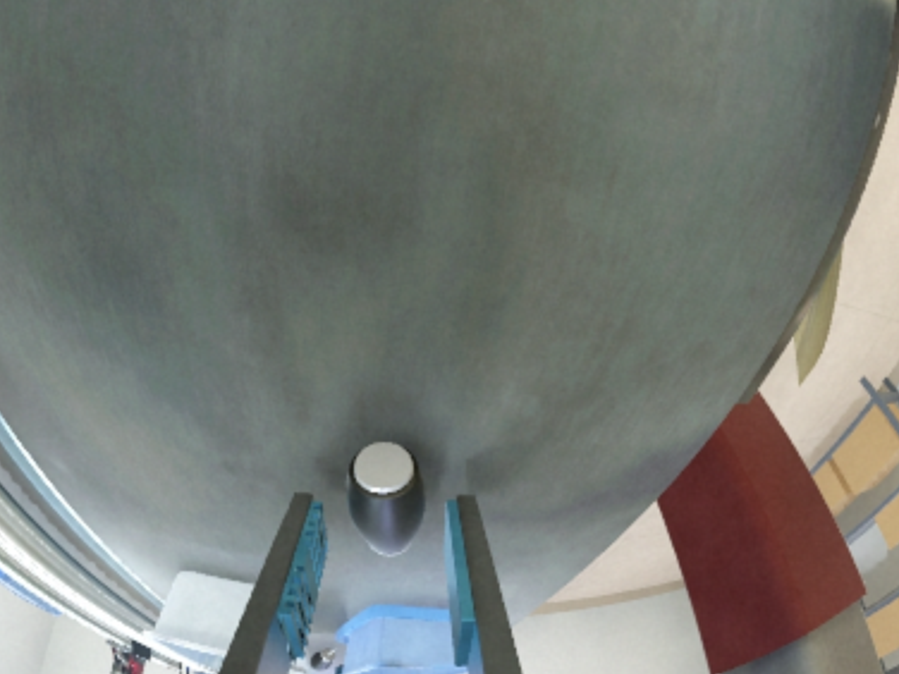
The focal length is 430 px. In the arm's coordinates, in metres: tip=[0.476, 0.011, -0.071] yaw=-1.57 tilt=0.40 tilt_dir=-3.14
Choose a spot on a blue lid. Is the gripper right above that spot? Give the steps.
Blue lid: pixel (407, 610)
Where the gripper would land: (386, 486)
Offset right in the picture ≈ 0.007 m
Offset up in the picture ≈ -0.151 m
Picture right, in the arm's axes = (cos(yaw), sin(yaw)) = (cos(-1.57), sin(-1.57)) = (0.001, -1.000)
Picture up, in the arm's axes = (-sin(yaw), cos(yaw)) = (1.000, 0.001)
Move = offset right · picture right + offset up · picture up = 0.007 · (0.001, -1.000) + (-0.151) · (1.000, 0.001) = (-0.151, -0.007) m
Target = tip + move = (0.476, 0.011) + (-0.151, -0.007) = (0.325, 0.004) m
Length of the move = √((-0.151)² + (-0.007)²) = 0.151 m
Lined up (within 0.02 m)? 0.151 ≥ 0.02, so no
